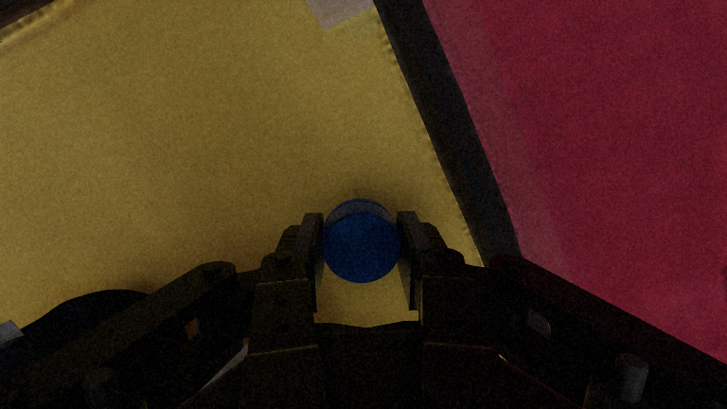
Pixel column 145, row 392 has a depth from the camera of 8.2 centimeters.
Of pixel column 555, row 352 and pixel column 372, row 387, the camera is farther from pixel column 555, row 352.
Comparing pixel column 198, row 337 and pixel column 503, row 362, the smaller distance from the camera belongs to pixel column 503, row 362.
Seen from the camera, pixel column 251, row 68 lies at a depth of 15.3 centimeters.
The camera is separated from pixel column 460, row 257 by 11.2 centimeters.
As the crow flies, pixel column 460, row 257 to pixel column 145, row 392 is 8.2 centimeters.
